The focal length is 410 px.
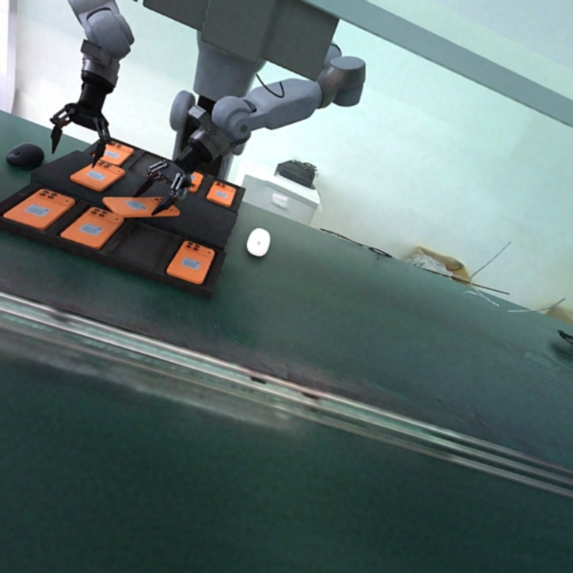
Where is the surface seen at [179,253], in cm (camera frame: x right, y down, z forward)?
(-24.0, -7.4, 91.0)

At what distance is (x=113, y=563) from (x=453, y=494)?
1.696 ft

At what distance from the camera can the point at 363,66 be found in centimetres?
105.4

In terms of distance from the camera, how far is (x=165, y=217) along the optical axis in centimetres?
102.1

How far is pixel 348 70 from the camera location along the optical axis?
103.3 cm

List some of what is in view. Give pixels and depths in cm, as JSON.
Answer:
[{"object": "tray", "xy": [134, 245], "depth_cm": 89.4}, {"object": "phone", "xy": [138, 204], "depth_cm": 92.7}, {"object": "black mouse", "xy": [27, 153], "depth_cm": 102.0}]

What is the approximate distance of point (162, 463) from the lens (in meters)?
0.52

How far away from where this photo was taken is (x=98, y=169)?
1.06 meters

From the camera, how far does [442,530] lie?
598 millimetres

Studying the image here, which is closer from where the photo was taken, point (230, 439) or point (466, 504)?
point (230, 439)

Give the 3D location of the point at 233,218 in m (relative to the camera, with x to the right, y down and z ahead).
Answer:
(-0.155, -0.196, 1.179)

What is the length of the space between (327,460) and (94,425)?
13.33 inches

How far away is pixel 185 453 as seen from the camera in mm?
547

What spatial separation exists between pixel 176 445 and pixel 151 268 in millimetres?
395

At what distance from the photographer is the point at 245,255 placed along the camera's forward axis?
107.4 centimetres

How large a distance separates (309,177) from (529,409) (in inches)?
64.36

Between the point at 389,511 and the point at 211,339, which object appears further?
the point at 211,339

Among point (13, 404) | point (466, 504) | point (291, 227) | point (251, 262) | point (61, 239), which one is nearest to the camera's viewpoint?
point (13, 404)
